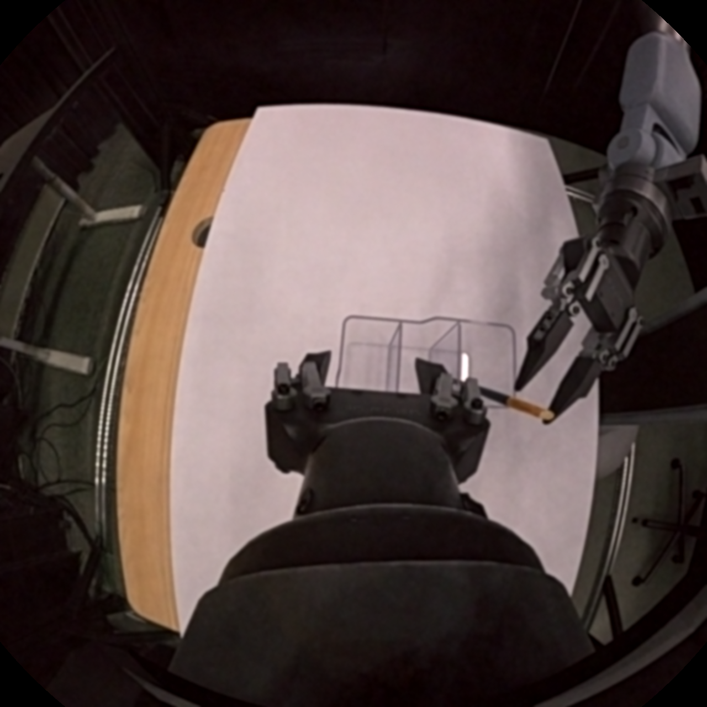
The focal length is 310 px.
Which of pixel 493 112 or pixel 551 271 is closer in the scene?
pixel 551 271

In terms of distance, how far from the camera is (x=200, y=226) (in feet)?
1.234

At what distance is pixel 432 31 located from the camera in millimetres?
782

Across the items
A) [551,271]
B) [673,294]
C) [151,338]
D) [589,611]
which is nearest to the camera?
[551,271]

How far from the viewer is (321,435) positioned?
0.327 feet

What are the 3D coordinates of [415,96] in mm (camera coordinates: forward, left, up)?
(1133, -298, 1232)

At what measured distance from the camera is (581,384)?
0.174 meters

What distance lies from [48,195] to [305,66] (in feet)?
4.262

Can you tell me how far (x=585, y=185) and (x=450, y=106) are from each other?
82.1 centimetres

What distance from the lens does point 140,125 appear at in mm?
893

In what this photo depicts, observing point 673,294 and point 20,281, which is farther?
point 673,294

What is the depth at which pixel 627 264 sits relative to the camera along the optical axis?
6.49 inches

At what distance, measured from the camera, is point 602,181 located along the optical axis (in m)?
0.237

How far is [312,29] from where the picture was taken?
0.752 m

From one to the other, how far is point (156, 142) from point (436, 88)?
135.1cm

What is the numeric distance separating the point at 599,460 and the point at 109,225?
220.8cm

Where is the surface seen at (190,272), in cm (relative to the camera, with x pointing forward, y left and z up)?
(35.5, 20.7, 10.4)
